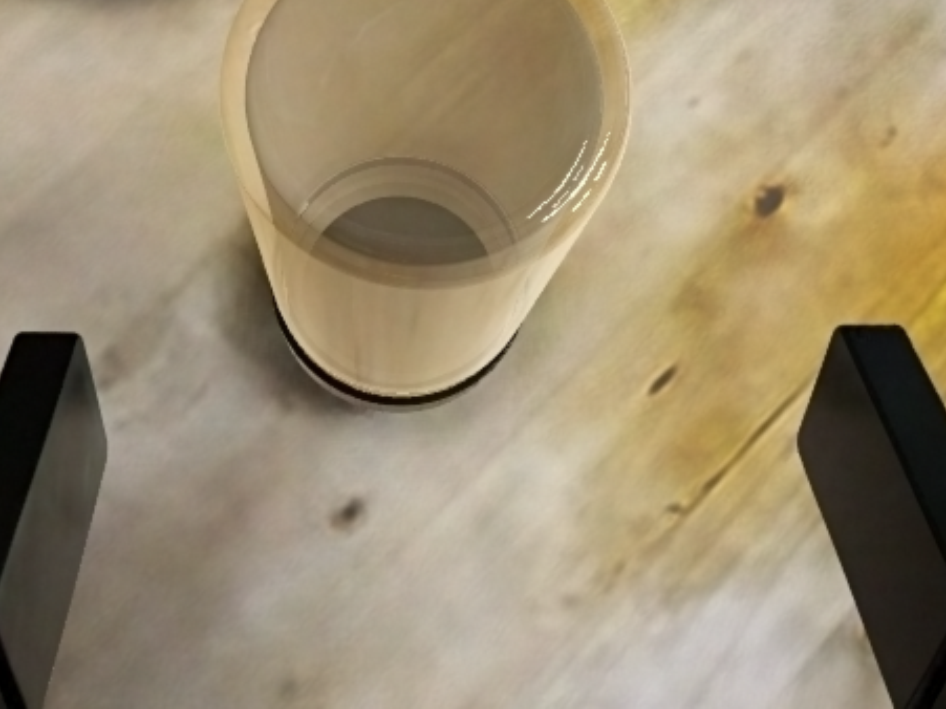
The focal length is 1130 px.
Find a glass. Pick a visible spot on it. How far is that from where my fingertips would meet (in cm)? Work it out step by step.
Where the fingertips would meet: pixel (452, 312), depth ≈ 14.4 cm
Glass: pixel (443, 194), depth ≈ 12.4 cm
Ahead = object depth − fingertip depth = 12.4 − 14.4 = -2.0 cm
Right of the fingertips ≈ -0.2 cm
Down from the fingertips ≈ -1.4 cm
Distance = √(ahead² + right² + down²) = √((-2.0)² + (-0.2)² + (-1.4)²) = 2.4 cm
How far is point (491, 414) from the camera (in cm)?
22.2
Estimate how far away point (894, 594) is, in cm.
11.3
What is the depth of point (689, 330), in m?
0.227
